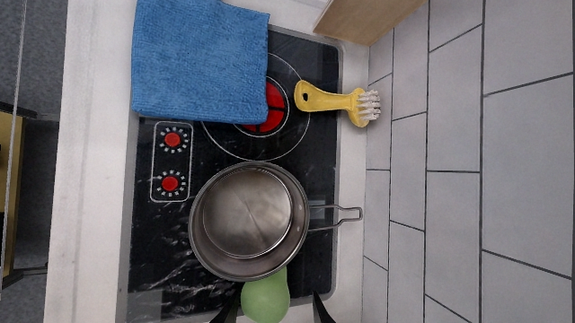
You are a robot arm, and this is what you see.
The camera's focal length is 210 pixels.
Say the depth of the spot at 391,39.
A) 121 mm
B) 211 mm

B) 211 mm

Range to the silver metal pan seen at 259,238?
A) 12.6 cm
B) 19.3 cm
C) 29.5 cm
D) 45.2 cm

B) 19.3 cm

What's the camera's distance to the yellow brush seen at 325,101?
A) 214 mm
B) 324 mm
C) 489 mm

A) 214 mm

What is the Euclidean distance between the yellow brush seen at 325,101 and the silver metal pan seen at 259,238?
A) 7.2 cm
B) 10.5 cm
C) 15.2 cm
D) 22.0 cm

C) 15.2 cm

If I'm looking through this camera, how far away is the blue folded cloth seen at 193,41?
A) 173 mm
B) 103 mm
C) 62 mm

A) 173 mm

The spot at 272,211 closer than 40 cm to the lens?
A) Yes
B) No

A) Yes

